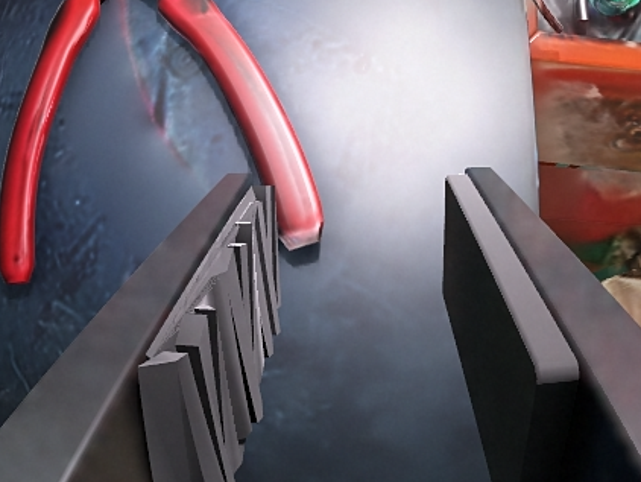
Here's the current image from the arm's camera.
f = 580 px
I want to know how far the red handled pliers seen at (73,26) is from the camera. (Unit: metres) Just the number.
0.182

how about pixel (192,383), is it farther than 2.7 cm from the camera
Yes.

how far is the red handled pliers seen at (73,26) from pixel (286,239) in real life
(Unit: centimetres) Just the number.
10.8

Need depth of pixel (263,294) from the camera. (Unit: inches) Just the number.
2.9

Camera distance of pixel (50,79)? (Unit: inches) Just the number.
7.1

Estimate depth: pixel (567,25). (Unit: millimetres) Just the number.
239

